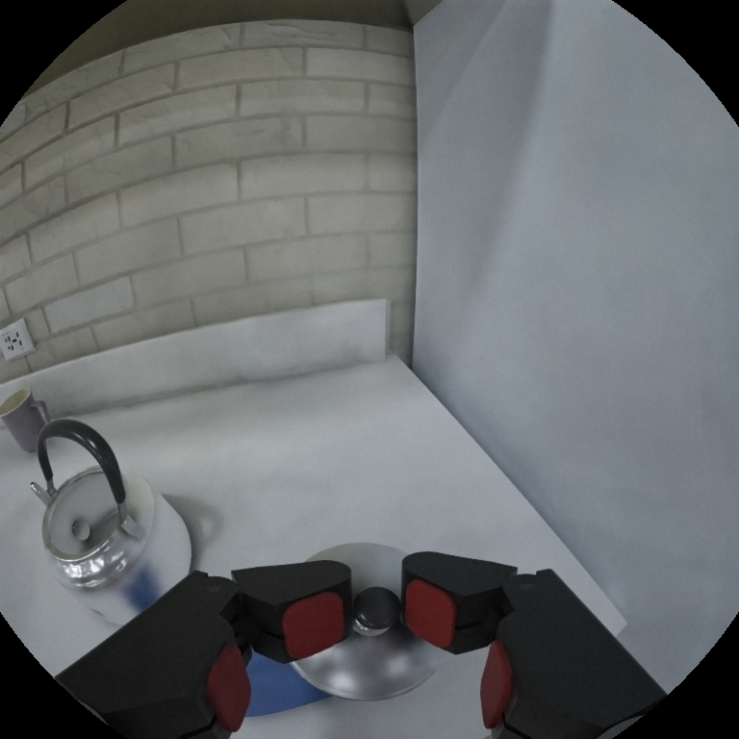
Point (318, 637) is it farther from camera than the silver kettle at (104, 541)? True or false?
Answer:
False
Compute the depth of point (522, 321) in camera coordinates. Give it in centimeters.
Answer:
30.7 cm
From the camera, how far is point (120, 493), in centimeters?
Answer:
16.0 cm
